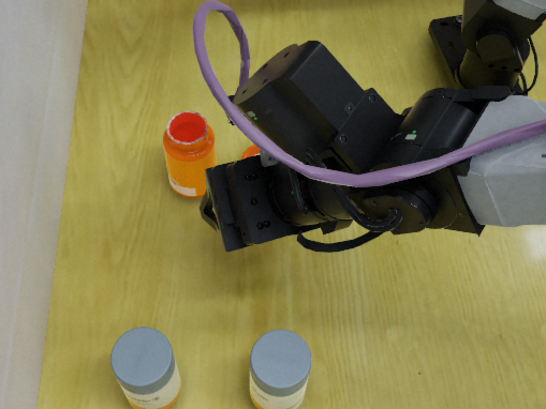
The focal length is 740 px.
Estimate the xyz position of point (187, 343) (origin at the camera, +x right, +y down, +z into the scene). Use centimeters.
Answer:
(-8.3, 13.3, 70.7)

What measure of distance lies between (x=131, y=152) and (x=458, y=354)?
1.323 feet

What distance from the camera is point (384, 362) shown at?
0.704m

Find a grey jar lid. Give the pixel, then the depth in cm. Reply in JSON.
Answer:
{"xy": [271, 365], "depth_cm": 60.0}

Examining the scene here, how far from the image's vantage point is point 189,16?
2.998 feet

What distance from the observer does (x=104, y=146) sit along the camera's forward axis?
0.815 meters

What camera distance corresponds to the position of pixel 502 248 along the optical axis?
76.7cm

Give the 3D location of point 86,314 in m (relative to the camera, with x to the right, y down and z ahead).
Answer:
(-0.183, 0.107, 0.718)

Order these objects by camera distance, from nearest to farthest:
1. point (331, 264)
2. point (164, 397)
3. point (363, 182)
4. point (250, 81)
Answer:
point (363, 182) < point (250, 81) < point (164, 397) < point (331, 264)

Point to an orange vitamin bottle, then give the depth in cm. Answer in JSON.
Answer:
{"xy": [182, 150], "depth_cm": 71.3}

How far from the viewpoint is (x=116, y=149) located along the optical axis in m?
0.814

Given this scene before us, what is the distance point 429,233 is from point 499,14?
0.753ft

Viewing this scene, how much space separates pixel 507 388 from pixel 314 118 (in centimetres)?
38.1

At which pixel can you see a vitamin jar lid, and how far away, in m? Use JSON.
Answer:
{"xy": [147, 350], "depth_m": 0.601}

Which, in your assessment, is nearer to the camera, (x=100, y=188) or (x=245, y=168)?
(x=245, y=168)

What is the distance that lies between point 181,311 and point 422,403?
243 mm

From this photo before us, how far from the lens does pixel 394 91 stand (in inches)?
34.04

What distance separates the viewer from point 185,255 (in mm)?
752

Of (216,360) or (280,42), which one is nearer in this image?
(216,360)

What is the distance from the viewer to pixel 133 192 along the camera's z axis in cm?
78.7
